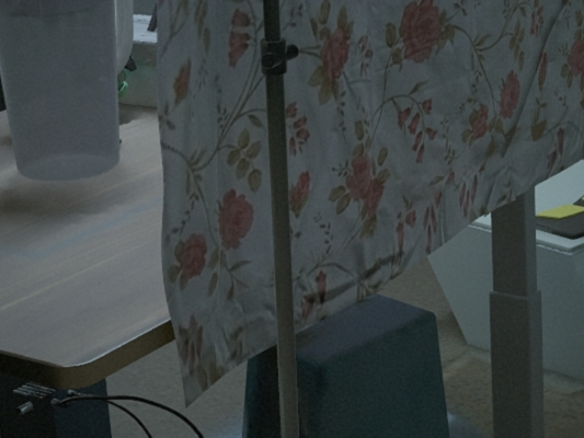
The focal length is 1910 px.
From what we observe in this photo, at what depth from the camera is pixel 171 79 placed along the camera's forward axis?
1.815 meters

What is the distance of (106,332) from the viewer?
194.0 centimetres

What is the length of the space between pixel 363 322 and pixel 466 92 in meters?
0.935

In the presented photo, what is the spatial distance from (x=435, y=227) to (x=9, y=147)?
624 mm

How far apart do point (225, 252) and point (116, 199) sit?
37.9cm

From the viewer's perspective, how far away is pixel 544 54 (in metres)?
2.531

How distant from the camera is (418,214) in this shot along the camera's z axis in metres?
2.301

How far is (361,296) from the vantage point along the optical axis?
87.11 inches

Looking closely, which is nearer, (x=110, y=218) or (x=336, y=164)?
(x=336, y=164)

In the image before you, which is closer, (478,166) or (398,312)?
(478,166)

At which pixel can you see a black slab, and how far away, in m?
[573, 226], 3.758 m

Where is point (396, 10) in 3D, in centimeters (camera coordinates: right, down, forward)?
(11.8, -23.8, 217.2)

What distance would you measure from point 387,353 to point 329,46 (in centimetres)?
119.3

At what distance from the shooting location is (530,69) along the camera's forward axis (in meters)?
2.506

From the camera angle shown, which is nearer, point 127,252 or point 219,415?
point 127,252

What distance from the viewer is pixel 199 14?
6.148ft

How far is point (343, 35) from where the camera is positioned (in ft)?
6.768

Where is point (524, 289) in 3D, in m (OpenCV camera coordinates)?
(0.396, 0.120, 3.251)
